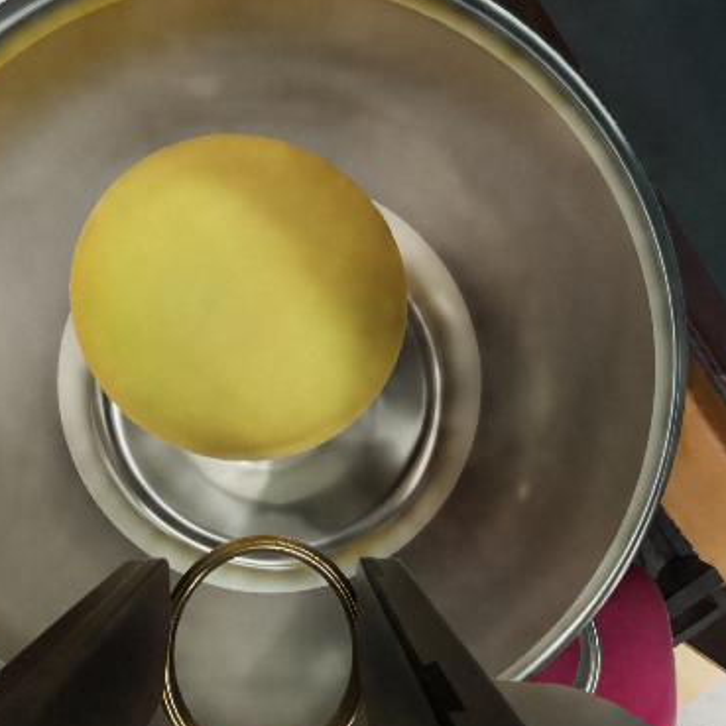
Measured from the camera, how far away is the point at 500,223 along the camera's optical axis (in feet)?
0.278

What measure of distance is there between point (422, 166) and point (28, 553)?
0.378 ft

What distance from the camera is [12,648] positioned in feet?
0.148

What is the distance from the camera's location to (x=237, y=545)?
58 millimetres

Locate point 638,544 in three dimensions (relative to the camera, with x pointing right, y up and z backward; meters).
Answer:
(0.045, -0.033, -0.069)

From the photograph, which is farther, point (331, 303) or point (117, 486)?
point (117, 486)

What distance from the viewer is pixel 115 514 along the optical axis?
0.091m

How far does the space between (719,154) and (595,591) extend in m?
0.091

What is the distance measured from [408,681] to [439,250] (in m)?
0.095

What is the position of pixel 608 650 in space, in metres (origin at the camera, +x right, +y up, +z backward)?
(0.071, -0.090, -0.112)

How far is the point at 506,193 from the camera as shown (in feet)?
0.258

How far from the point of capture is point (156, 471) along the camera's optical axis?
0.101 m

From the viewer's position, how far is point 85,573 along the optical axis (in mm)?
69

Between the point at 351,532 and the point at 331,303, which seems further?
the point at 351,532

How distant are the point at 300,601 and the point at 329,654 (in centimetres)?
2.2

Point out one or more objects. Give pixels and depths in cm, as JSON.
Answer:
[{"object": "yellow ball", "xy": [225, 351], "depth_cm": 4.9}]

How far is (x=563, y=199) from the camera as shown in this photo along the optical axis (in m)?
0.071

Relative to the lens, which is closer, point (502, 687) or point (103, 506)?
point (502, 687)
